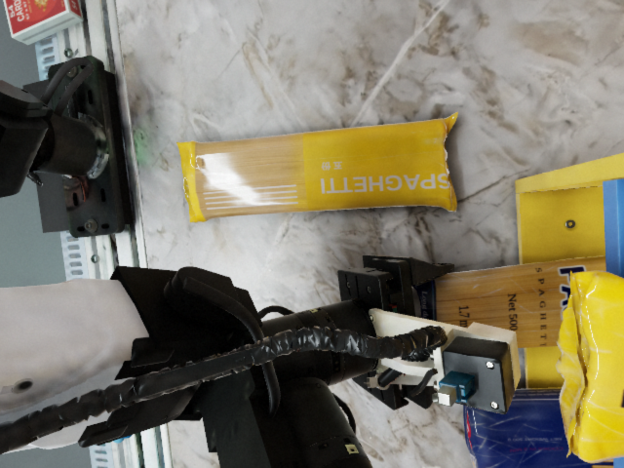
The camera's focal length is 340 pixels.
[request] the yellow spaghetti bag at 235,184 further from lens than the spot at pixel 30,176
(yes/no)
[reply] No
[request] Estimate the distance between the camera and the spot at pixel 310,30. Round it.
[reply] 0.34 meters
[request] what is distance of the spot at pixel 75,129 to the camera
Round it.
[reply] 0.35 meters
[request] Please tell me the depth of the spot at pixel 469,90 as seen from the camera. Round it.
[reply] 0.31 meters
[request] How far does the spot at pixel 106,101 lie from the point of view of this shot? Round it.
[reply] 0.38 meters
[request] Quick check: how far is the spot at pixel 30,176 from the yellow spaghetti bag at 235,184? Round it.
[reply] 0.27 meters
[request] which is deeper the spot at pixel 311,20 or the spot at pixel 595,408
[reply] The spot at pixel 311,20
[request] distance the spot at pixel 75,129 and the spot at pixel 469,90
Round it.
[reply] 0.39 meters
